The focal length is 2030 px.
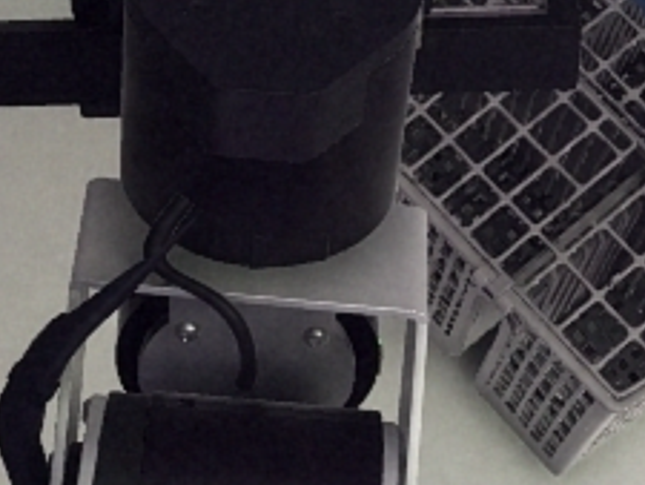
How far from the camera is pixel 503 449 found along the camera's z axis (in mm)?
795

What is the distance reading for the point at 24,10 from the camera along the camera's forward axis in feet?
2.77

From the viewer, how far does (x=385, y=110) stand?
1.263ft

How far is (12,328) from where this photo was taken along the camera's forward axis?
2.622ft

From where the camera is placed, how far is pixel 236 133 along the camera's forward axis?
0.36 meters

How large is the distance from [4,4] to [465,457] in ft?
0.88

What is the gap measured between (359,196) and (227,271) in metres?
0.03

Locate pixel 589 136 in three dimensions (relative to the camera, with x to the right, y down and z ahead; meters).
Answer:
(0.095, -0.038, 0.738)

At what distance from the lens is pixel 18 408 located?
1.272 feet

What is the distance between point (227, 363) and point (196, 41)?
91 mm

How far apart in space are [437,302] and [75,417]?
369mm

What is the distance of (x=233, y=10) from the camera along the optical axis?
0.38 meters

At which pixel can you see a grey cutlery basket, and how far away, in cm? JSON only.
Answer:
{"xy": [577, 165], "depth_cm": 76.0}

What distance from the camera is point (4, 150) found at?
0.82 m

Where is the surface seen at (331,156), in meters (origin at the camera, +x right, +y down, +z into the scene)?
(0.002, -0.016, 0.382)
